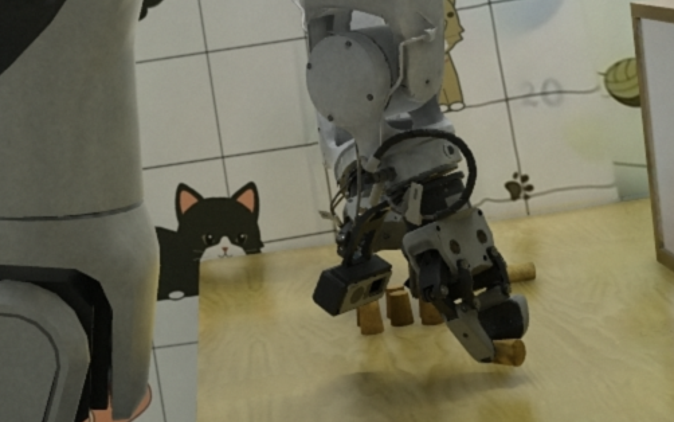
### Checking: how far is the point at 608,149 from my camera right now?
a. 5ft
b. 7ft
c. 12ft
d. 18ft
b

### Distance between the point at 516,234 and the point at 148,233 please
a. 8ft
b. 3ft
c. 2ft
d. 5ft
c

### which of the point at 516,234 and the point at 313,336 does the camera see from farther away
a. the point at 516,234
b. the point at 313,336
a

### The point at 203,320 is how far from the camera?
a. 4ft
b. 2ft
c. 10ft
d. 6ft
d

### Let me check the distance from the point at 220,77 to the point at 502,110. No need to be exact.
1ft.

